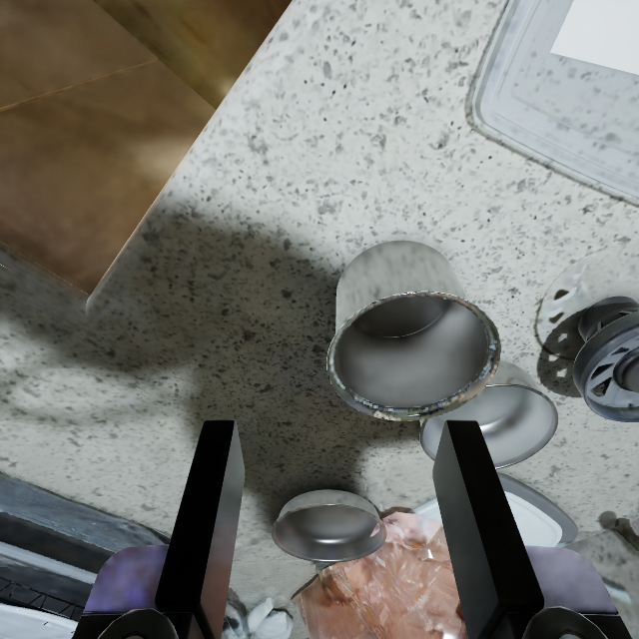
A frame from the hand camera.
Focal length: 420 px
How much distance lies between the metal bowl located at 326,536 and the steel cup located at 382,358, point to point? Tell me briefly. About 13.0 inches.
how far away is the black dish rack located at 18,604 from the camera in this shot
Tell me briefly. 18.5 inches, roughly.
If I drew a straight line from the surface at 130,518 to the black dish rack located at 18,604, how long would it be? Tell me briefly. 5.3 inches
